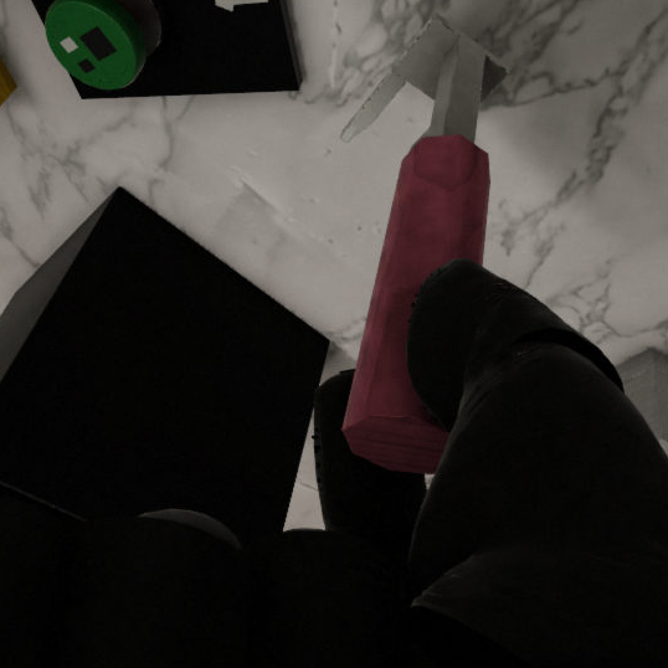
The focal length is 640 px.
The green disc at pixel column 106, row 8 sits 19.6 cm from the camera.
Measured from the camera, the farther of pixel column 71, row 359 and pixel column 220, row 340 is pixel column 220, row 340.
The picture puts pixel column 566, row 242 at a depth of 27.8 cm.
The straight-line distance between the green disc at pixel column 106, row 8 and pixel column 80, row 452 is 15.8 cm.
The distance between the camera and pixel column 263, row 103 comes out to 25.1 cm.
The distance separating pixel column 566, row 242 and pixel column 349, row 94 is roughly 11.3 cm.
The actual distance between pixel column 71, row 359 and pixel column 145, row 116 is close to 10.6 cm.
